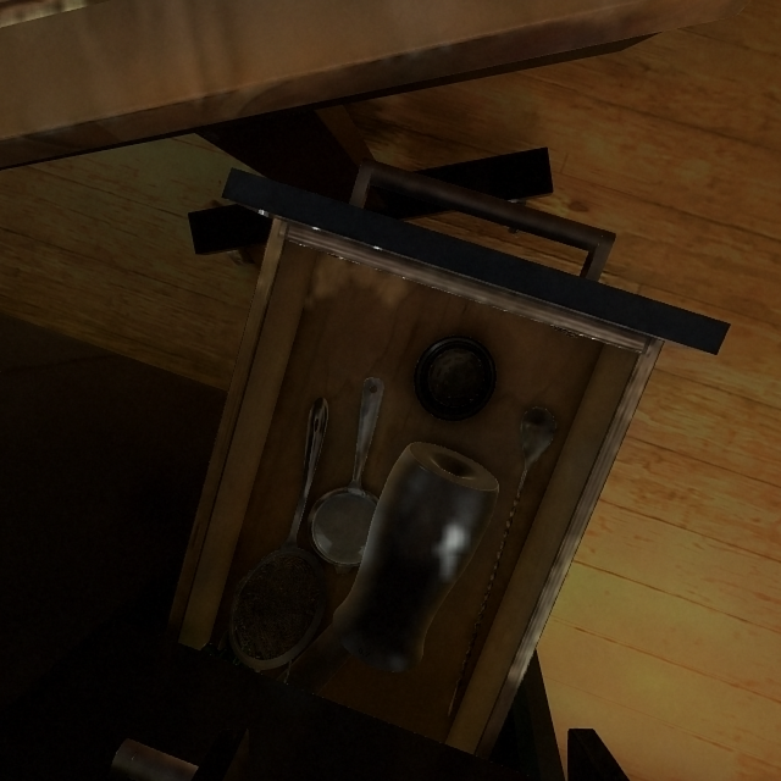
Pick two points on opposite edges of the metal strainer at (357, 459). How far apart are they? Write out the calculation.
Physical span ~ 16.2 cm
Endpoints: (328, 562), (380, 379)
Span in the image = sqrt((380 - 328)**2 + (562 - 379)**2) = 190 px
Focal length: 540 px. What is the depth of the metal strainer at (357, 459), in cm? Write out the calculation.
Distance = focal length * physical span / span in the image = 540 * 16.2 / 190 = 46.0 cm
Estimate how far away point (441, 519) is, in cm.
37.6
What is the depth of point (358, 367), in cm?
45.3
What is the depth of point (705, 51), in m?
0.907
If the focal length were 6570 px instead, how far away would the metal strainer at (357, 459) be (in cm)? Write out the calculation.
Distance = focal length * physical span / span in the image = 6570 * 16.2 / 190 = 560.2 cm
